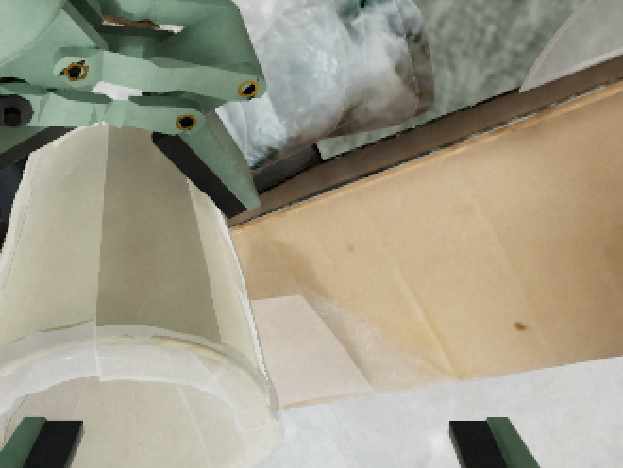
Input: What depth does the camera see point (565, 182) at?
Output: It's roughly 0.314 meters from the lens.
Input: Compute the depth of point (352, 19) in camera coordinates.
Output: Roughly 0.488 meters from the viewpoint.
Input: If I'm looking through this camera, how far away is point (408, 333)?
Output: About 0.384 meters from the camera.
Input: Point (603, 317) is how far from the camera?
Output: 0.336 meters from the camera.
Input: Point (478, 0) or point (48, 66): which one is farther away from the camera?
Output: Point (478, 0) is more distant.
